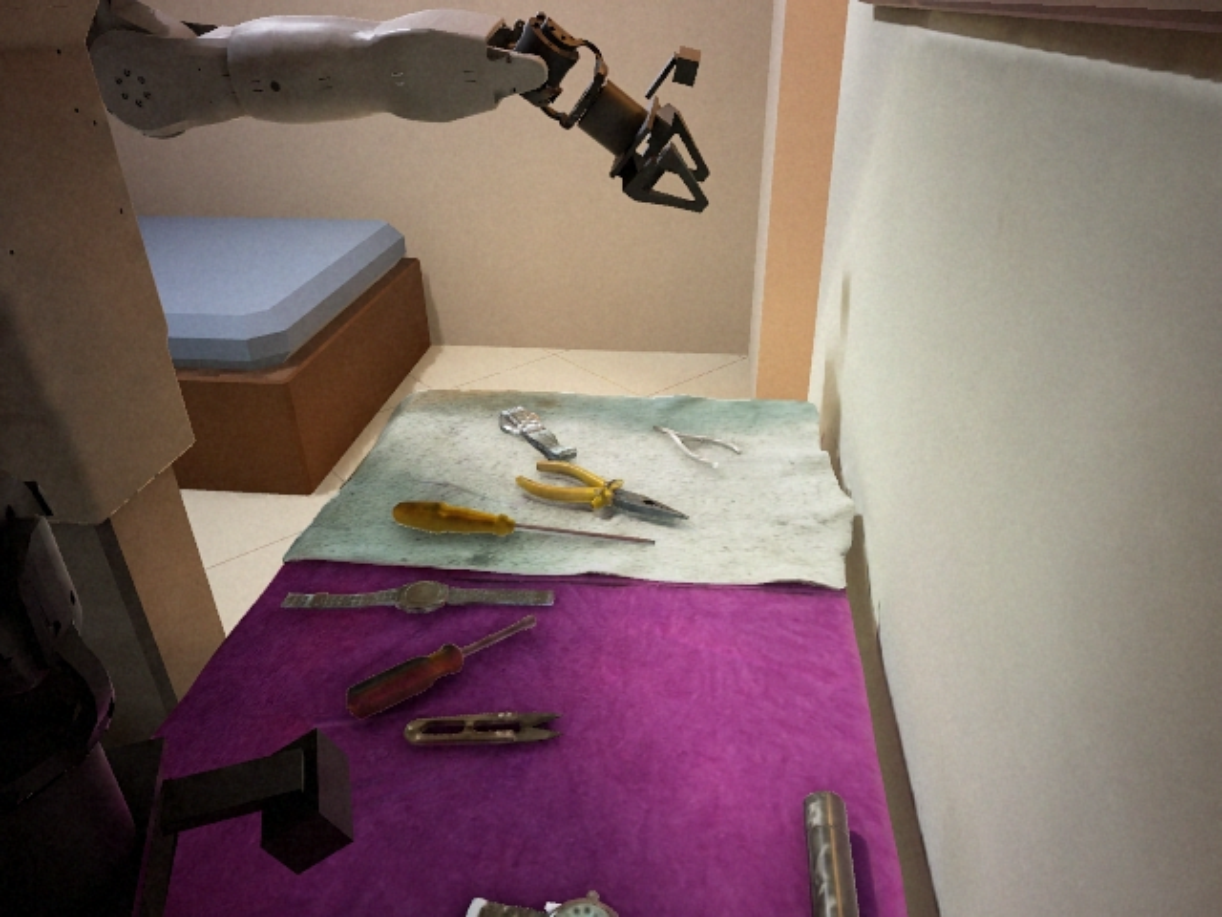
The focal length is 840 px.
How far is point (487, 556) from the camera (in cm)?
66.2
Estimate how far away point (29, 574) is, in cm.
23.8
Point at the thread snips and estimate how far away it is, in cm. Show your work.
Position in the image: (478, 738)
Opposite edges: (404, 728), (537, 728)
Size in the image = 537 - 404 = 133 px
True size ≈ 8.1 cm
Depth = focal length · true size / size in the image = 840 · 8.1 / 133 = 51.2 cm
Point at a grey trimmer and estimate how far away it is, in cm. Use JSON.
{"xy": [821, 807], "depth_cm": 43.8}
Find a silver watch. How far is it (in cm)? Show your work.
Position in the image: (407, 595)
Opposite edges: (286, 597), (553, 597)
Size in the image = 553 - 286 = 267 px
True size ≈ 20.0 cm
Depth = focal length · true size / size in the image = 840 · 20.0 / 267 = 62.9 cm
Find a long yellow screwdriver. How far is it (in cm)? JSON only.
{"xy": [409, 516], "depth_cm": 68.5}
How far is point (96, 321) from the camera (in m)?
0.750
